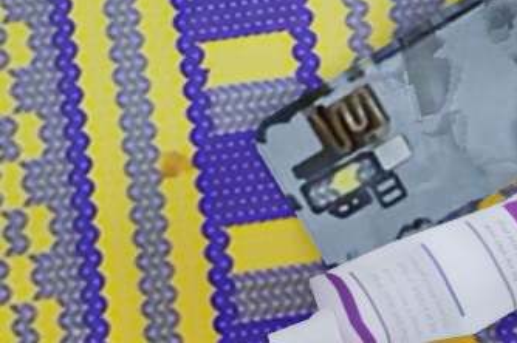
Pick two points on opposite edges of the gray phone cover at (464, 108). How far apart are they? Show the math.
Real size ≈ 7.6 cm
Edge pixels: (414, 27), (510, 182)
Apparent size = sqrt((510 - 414)^2 + (182 - 27)^2) = 182 px
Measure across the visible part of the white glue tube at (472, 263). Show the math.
Real size ≈ 4.3 cm
Edge pixels: (453, 221), (499, 319)
Apparent size = sqrt((499 - 453)^2 + (319 - 221)^2) = 108 px
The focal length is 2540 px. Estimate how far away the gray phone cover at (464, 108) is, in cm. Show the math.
Depth = focal length * real size / apparent size = 2540 * 7.6 / 182 = 106.1 cm
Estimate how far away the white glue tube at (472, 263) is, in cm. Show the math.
Depth = focal length * real size / apparent size = 2540 * 4.3 / 108 = 101.1 cm
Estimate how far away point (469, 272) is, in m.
1.002
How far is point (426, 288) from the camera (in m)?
1.001
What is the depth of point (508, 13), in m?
1.043
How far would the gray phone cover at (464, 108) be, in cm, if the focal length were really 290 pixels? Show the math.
Depth = focal length * real size / apparent size = 290 * 7.6 / 182 = 12.1 cm
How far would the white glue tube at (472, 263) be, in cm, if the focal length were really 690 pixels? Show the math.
Depth = focal length * real size / apparent size = 690 * 4.3 / 108 = 27.5 cm
